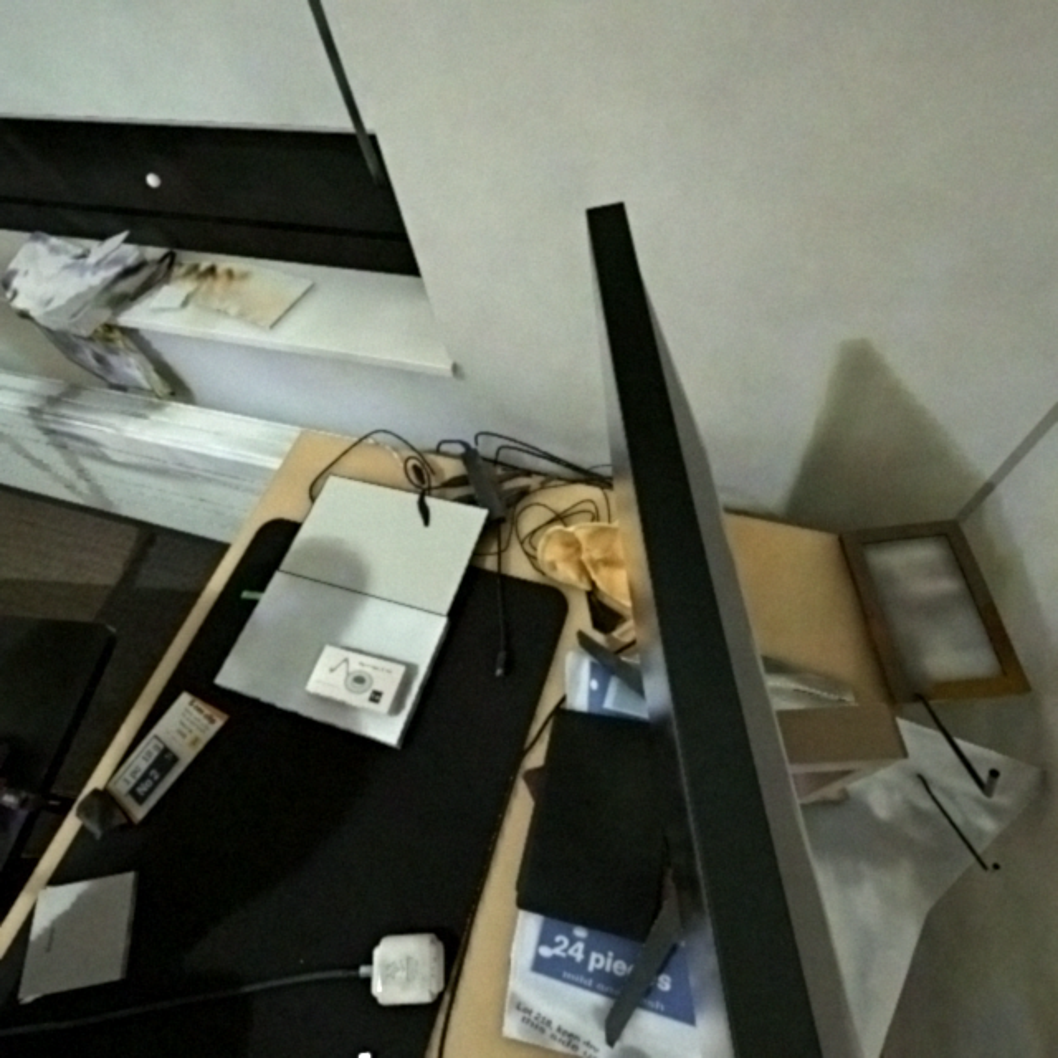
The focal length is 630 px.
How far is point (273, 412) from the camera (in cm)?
115.2
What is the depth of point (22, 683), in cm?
75.5
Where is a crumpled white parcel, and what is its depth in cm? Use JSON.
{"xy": [93, 300], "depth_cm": 97.6}
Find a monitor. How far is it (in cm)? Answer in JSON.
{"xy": [764, 852], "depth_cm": 18.3}
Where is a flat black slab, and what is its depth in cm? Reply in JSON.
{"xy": [569, 868], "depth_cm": 51.8}
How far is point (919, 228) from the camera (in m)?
0.530
